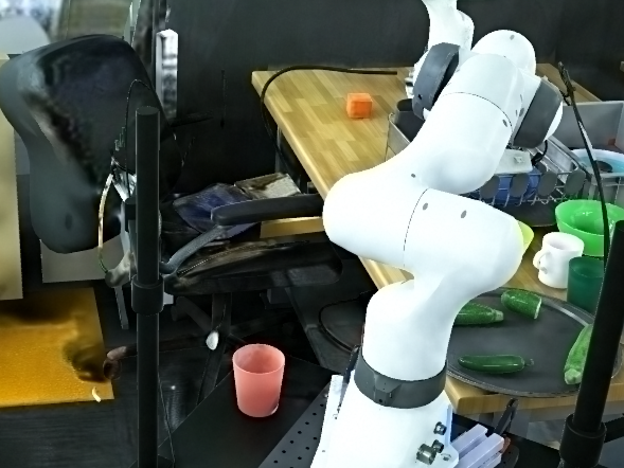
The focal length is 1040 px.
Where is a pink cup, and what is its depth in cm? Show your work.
Location: (265, 371)
Endpoints: (259, 344), (259, 417)
Apparent size = 417 - 344 = 73 px
Real size: about 11.1 cm
Distance = focal length * real size / apparent size = 1040 * 11.1 / 73 = 158.1 cm
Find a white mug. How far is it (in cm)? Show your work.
Location: (556, 269)
Endpoints: (545, 283), (567, 234)
Apparent size = sqrt((567 - 545)^2 + (283 - 234)^2) = 54 px
Real size: about 10.5 cm
Distance = focal length * real size / apparent size = 1040 * 10.5 / 54 = 202.2 cm
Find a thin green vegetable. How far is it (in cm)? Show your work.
Location: (504, 365)
Endpoints: (458, 363), (533, 363)
Apparent size = 533 - 458 = 75 px
Real size: about 12.3 cm
Distance = focal length * real size / apparent size = 1040 * 12.3 / 75 = 170.6 cm
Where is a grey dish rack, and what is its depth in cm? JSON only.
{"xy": [555, 155], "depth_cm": 228.3}
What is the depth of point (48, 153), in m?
2.710
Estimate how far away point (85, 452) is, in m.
2.644
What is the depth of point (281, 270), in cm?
259.0
